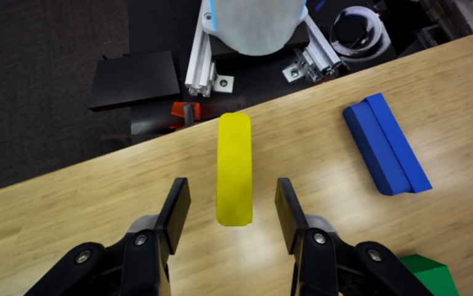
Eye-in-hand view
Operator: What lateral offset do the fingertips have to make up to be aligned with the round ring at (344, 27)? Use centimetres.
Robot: 21.6 cm to the right, roughly.
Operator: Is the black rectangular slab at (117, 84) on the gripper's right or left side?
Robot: For the black rectangular slab at (117, 84), it's left.
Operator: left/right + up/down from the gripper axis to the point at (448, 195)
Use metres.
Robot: The in-plane displacement from the gripper axis to the point at (448, 195) amounts to 0.283 m to the right and 0.082 m down.
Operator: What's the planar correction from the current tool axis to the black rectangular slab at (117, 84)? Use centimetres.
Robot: Go 23.1 cm to the left and 3.2 cm up.
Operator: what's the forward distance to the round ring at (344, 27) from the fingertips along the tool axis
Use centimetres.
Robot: 31.5 cm in the pointing direction.
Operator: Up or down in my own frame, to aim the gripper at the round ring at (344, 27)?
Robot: For pointing at the round ring at (344, 27), the required vertical shift in the end effector's frame is up.
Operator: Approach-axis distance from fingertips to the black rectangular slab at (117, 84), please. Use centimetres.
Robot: Approximately 26.0 cm.
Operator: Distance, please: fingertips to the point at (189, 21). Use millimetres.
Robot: Roughly 408 mm.
